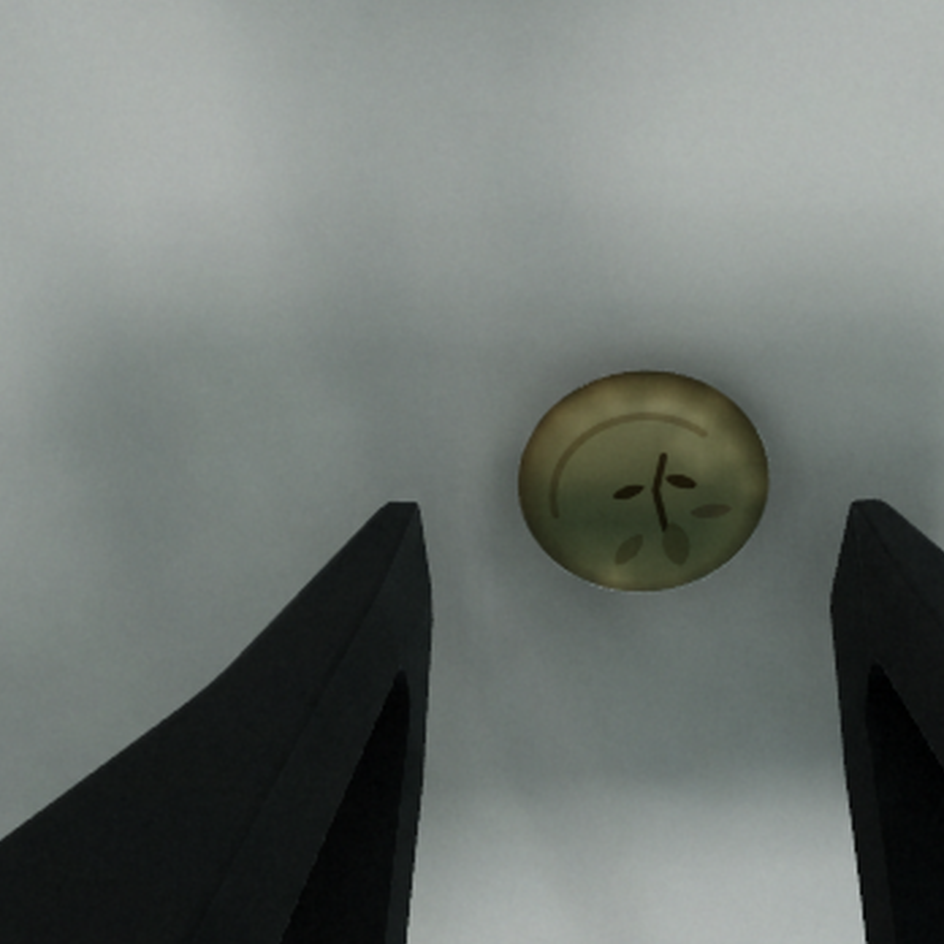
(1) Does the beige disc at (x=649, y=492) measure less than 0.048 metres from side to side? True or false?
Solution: true
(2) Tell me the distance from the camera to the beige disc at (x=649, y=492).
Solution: about 0.101 metres
